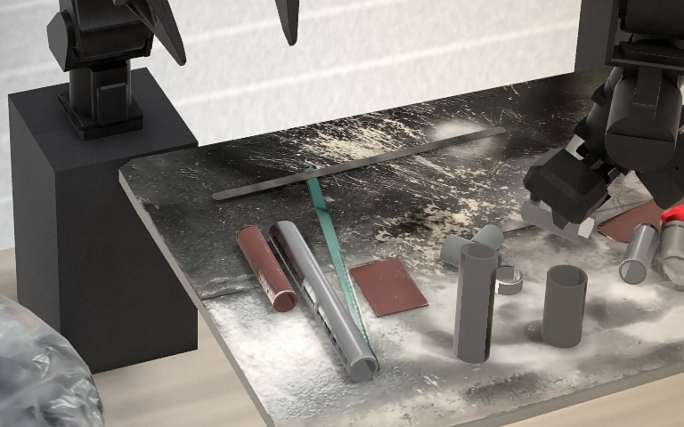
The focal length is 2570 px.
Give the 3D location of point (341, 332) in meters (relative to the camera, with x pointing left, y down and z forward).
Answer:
(0.000, 0.098, 2.118)

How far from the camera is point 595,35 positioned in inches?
104.69

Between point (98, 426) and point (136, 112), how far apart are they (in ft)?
0.979

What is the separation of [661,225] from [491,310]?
9.87 inches

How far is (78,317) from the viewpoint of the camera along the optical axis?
2.446 metres

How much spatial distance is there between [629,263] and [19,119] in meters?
0.598

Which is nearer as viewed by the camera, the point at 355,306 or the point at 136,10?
the point at 136,10

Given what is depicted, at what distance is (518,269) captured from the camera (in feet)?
7.276

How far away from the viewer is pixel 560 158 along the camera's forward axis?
2.156 metres

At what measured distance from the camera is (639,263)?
2.212 meters

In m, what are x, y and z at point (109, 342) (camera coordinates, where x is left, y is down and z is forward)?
(0.225, 0.125, 2.479)

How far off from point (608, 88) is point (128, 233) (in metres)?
0.513

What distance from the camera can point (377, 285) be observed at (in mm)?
2208

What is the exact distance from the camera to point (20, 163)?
96.67 inches

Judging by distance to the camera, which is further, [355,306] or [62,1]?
[62,1]

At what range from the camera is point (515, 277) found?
2.223 meters
